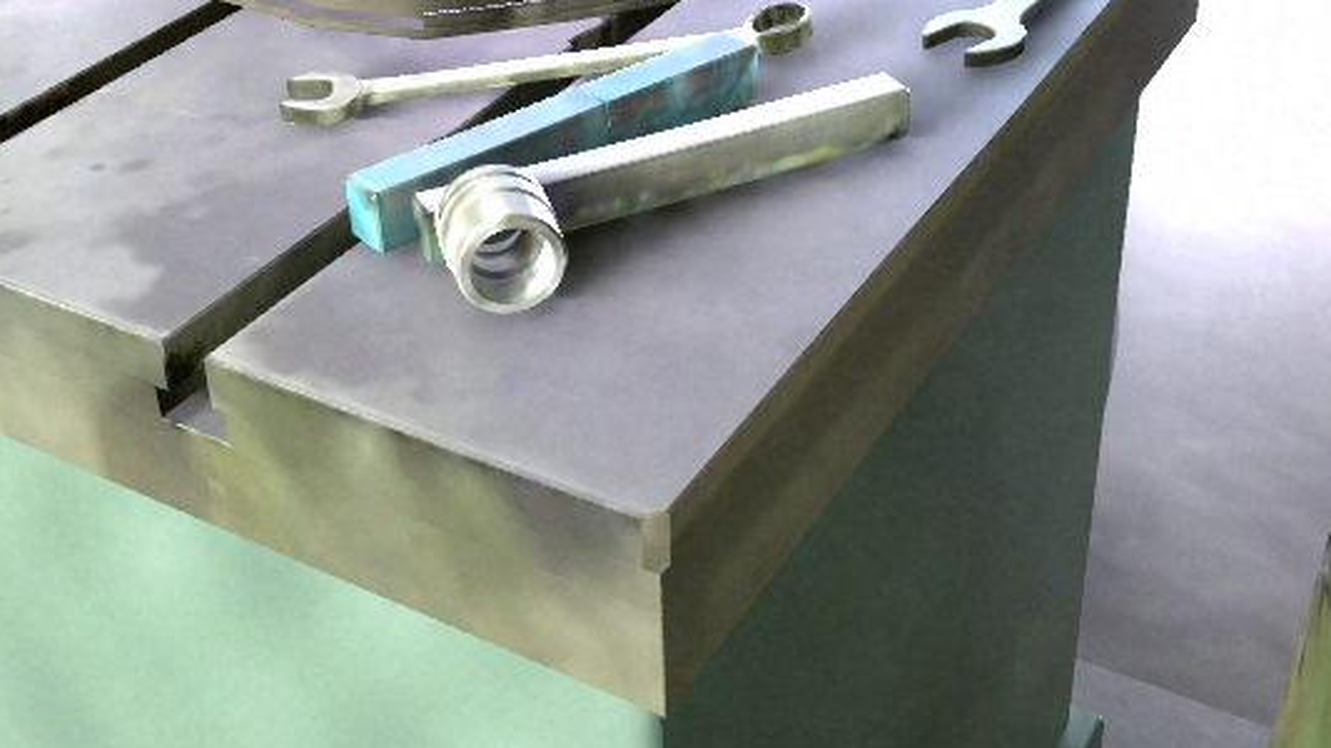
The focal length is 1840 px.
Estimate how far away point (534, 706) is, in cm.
60.7
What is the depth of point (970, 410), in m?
0.81
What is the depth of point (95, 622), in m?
0.75
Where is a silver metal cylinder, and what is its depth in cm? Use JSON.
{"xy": [504, 188], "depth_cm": 59.9}
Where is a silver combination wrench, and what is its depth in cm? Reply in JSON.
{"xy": [998, 23], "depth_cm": 75.8}
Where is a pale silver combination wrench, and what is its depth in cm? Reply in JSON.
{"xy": [342, 108], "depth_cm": 73.0}
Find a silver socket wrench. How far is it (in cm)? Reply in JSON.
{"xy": [594, 198], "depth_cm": 63.8}
